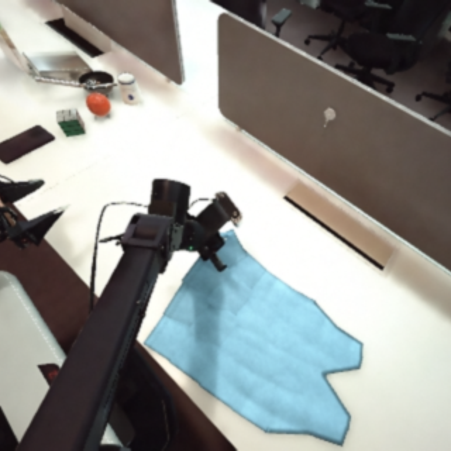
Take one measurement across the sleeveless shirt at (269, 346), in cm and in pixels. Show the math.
Real size: about 45.2 cm
Opposite edges: (182, 281), (342, 402)
Size in the image = sqrt((342 - 182)^2 + (402 - 281)^2) = 201 px
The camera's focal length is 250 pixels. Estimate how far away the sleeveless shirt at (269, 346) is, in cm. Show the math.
Depth = focal length * real size / size in the image = 250 * 45.2 / 201 = 56.2 cm
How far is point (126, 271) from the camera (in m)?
0.277
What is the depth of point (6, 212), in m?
0.486
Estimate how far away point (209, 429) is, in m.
1.091
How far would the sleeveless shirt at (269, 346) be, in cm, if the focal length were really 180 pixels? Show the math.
Depth = focal length * real size / size in the image = 180 * 45.2 / 201 = 40.5 cm
